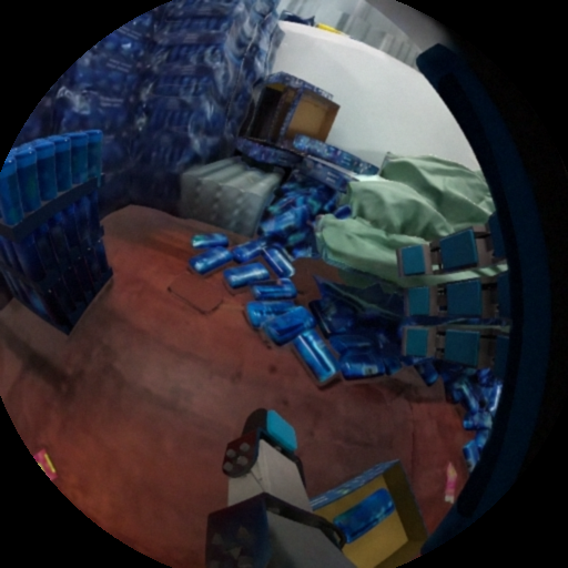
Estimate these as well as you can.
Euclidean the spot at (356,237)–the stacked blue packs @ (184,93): 39 cm
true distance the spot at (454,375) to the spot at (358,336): 21 cm
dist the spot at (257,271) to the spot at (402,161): 34 cm
